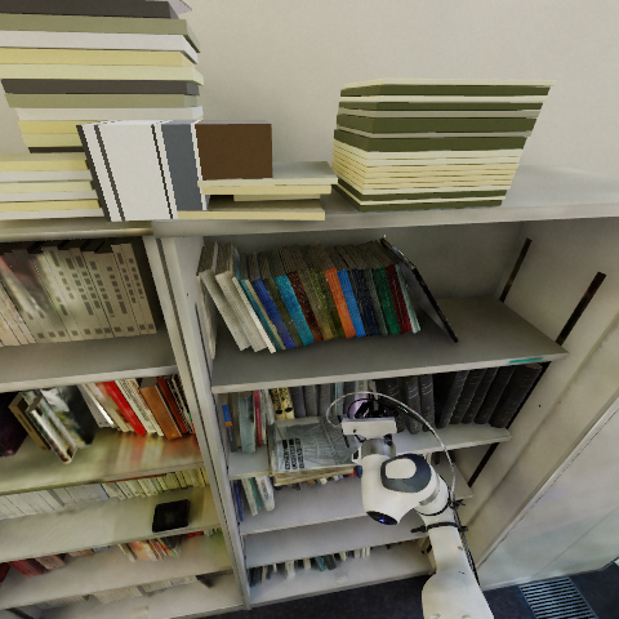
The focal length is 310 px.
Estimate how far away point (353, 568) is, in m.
1.652
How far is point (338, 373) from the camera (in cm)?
77.0
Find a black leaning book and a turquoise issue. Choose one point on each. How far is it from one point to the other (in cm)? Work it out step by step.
Black leaning book: pixel (413, 271), depth ~ 70.8 cm
Turquoise issue: pixel (277, 276), depth ~ 72.6 cm
Difference in the image plane ~ 30.8 cm
Depth difference = 72.6 - 70.8 = 1.8 cm
Total distance = sqrt(difference in the image plane**2 + depth difference**2) = sqrt(30.8**2 + 1.8**2) = 30.9 cm
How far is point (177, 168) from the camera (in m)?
0.424
